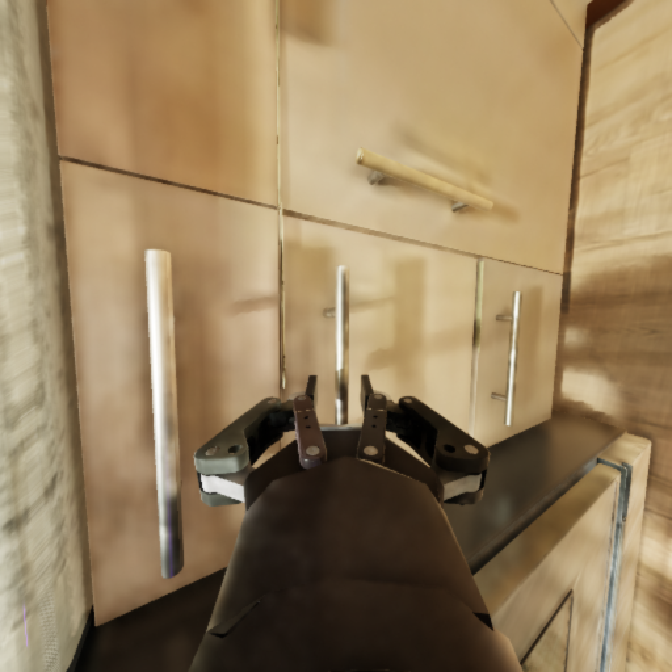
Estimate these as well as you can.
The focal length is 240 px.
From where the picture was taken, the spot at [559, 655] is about 0.273 m away.
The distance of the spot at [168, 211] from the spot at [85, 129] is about 0.054 m.
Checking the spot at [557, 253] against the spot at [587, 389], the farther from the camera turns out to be the spot at [587, 389].
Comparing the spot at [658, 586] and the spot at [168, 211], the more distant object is the spot at [658, 586].
